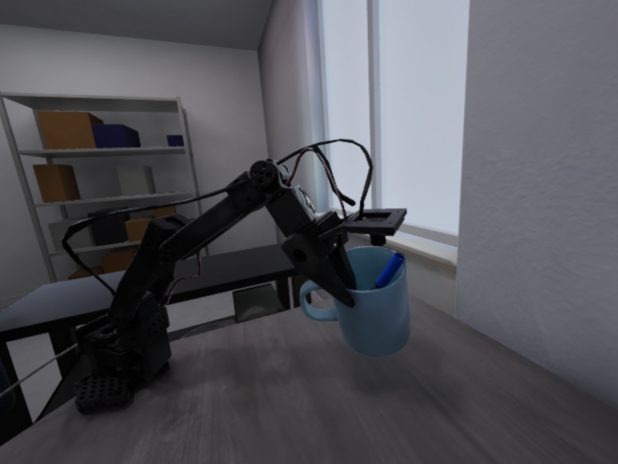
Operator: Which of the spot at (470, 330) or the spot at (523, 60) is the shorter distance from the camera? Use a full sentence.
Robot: The spot at (470, 330) and the spot at (523, 60) differ in depth, and the closer of them is the spot at (523, 60).
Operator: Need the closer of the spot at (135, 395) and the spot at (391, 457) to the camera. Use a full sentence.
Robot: From the camera's viewpoint, the closer of the spot at (135, 395) and the spot at (391, 457) is the spot at (391, 457).
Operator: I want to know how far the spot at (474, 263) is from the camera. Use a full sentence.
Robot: Measured from the camera, the spot at (474, 263) is 408 millimetres away.
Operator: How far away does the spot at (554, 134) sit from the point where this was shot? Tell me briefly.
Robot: The depth of the spot at (554, 134) is 282 millimetres.
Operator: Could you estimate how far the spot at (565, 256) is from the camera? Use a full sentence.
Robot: Looking through the camera, the spot at (565, 256) is about 295 millimetres away.
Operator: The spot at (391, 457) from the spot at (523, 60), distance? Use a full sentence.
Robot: The actual distance between the spot at (391, 457) and the spot at (523, 60) is close to 481 millimetres.
